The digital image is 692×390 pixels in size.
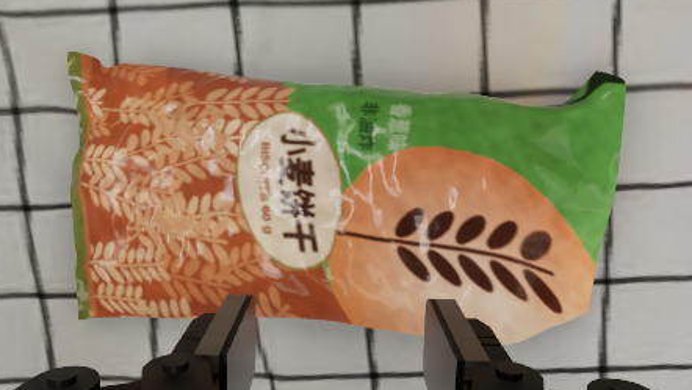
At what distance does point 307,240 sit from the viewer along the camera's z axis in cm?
20.9

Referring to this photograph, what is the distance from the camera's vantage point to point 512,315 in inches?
8.54

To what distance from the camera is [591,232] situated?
224mm

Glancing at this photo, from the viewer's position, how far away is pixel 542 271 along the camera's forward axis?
0.218 metres

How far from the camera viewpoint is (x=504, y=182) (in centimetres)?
21.0

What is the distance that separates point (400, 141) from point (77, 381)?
0.132 metres

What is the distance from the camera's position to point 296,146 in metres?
0.207

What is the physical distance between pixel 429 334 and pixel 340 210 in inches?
2.73

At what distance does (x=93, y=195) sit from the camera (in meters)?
0.223

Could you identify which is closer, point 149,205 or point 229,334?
point 229,334

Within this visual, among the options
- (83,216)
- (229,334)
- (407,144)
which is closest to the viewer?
(229,334)

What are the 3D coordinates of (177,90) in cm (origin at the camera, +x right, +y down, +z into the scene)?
(-6.1, -3.8, 21.5)

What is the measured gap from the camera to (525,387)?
10.6 cm

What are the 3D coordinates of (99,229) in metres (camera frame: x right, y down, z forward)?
(-0.093, 0.013, 0.224)

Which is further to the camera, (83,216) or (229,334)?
(83,216)

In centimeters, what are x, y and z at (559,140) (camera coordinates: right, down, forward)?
(7.6, -2.0, 21.7)

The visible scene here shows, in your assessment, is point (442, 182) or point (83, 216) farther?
point (83, 216)

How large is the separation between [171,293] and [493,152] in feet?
0.416

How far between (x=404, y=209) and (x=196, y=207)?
7.3cm

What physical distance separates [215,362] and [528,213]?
0.133 m

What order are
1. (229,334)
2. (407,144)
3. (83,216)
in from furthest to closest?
(83,216), (407,144), (229,334)

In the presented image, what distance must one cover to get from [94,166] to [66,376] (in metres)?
0.133

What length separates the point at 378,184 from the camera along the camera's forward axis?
0.677 ft
